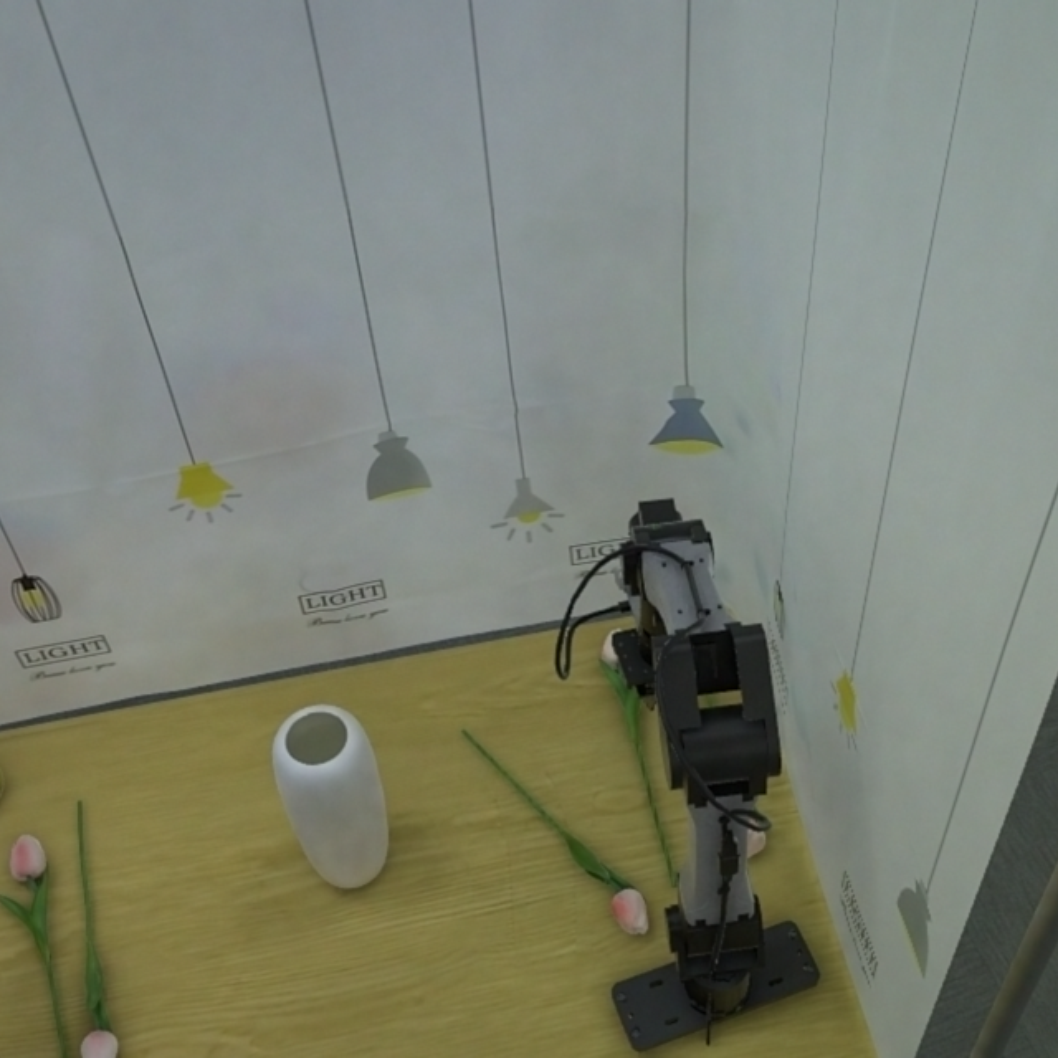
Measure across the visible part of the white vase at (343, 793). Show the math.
Physical span ~ 9.6 cm
Edges: (286, 808), (381, 785)
Apparent span = sqrt((381 - 286)**2 + (808 - 785)**2) = 98 px
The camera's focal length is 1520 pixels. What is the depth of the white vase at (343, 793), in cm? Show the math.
Depth = focal length * physical span / apparent span = 1520 * 9.6 / 98 = 148.9 cm
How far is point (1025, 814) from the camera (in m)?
2.434
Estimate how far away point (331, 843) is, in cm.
148.8
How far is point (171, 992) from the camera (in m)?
1.525
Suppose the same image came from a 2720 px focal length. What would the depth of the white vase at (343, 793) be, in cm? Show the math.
Depth = focal length * physical span / apparent span = 2720 * 9.6 / 98 = 266.4 cm
